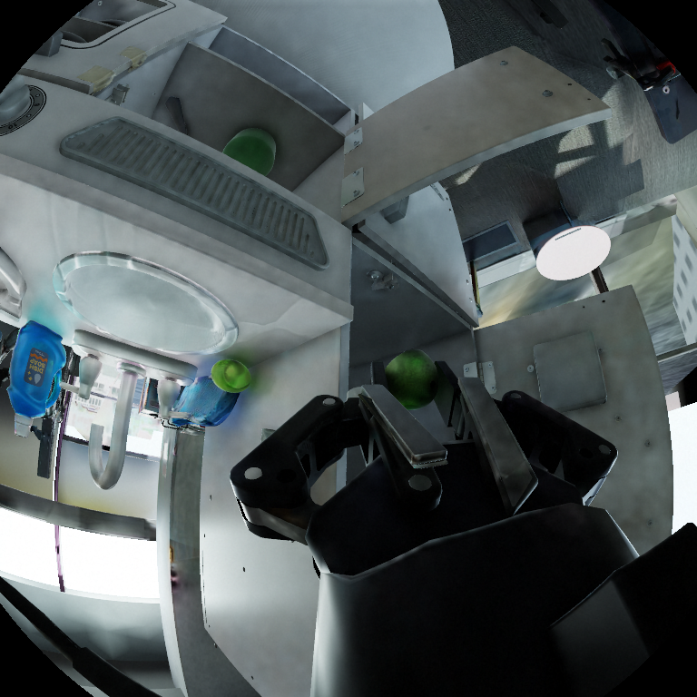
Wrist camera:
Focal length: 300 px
Q1. Next: the point at (284, 279) or the sink basin at (116, 299), which is closer to the camera?
A1. the point at (284, 279)

Q2. the depth at the blue soap bottle at (32, 368), in metres?
A2. approx. 0.187m

Q3. Distance from the point at (214, 125) to the toy lime at (230, 372), in metres?
A3. approx. 0.308m

